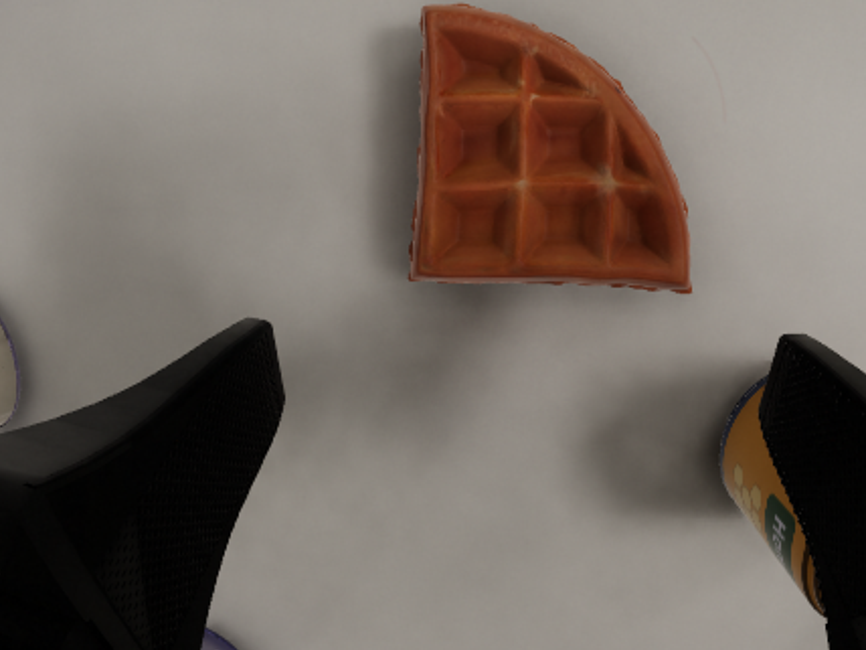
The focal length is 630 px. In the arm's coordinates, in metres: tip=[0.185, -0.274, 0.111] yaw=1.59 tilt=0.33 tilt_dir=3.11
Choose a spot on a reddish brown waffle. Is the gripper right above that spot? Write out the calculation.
Reddish brown waffle: at (589, 209)
Going straight down, the gripper lands at: (514, 291)
Offset right in the picture ~ 0.020 m
Offset up in the picture ~ 0.030 m
Picture right, in the arm's axes = (cos(yaw), sin(yaw)) = (cos(1.59), sin(1.59)) = (-0.019, 1.000)
Picture up, in the arm's axes = (-sin(yaw), cos(yaw)) = (-1.000, -0.019)
Move = offset right * picture right + offset up * picture up = 0.020 * (-0.019, 1.000) + 0.030 * (-1.000, -0.019) = (-0.030, 0.019) m
Target = tip + move = (0.185, -0.274) + (-0.030, 0.019) = (0.155, -0.255) m
Length of the move = sqrt((-0.030)**2 + 0.019**2) = 0.036 m
Lined up (within 0.02 m)? 0.036 >= 0.02, so no
